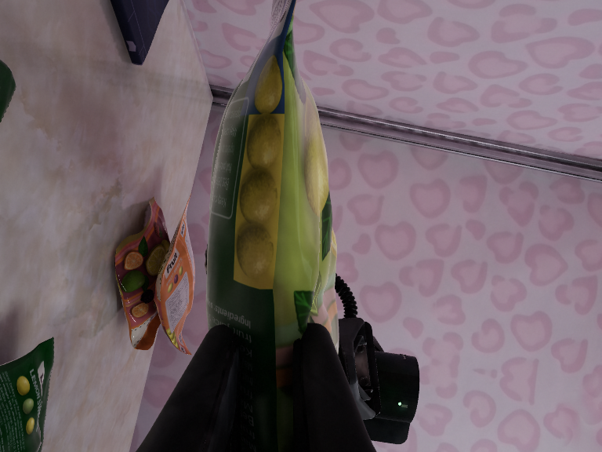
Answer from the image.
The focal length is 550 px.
Prompt: What's the z-distance of the point at x=109, y=224 from the camera? Report lengths in mm.
Response: about 532mm

Prompt: Which lies at a shorter distance from the camera: the yellow green snack bag located at x=287, y=162 or the point at x=462, y=34?
Response: the yellow green snack bag located at x=287, y=162

Prompt: What's the distance from my viewpoint to the point at x=297, y=214? Report lengths in mm.
Response: about 92mm

Prompt: Is the point at x=468, y=350 farther from the camera than the point at x=289, y=197? (yes/no)
Response: yes

Prompt: Where along the depth axis is the point at x=524, y=376, counting from the camera? Report lengths in mm.
Response: about 928mm

Prompt: distance from camera to the point at x=523, y=393? Report lengths in mm.
Response: about 924mm

Prompt: Could you tell me how far apart the point at x=289, y=197 and the yellow green snack bag located at x=287, y=162 really are? Report lengths in mm.
Response: about 6mm

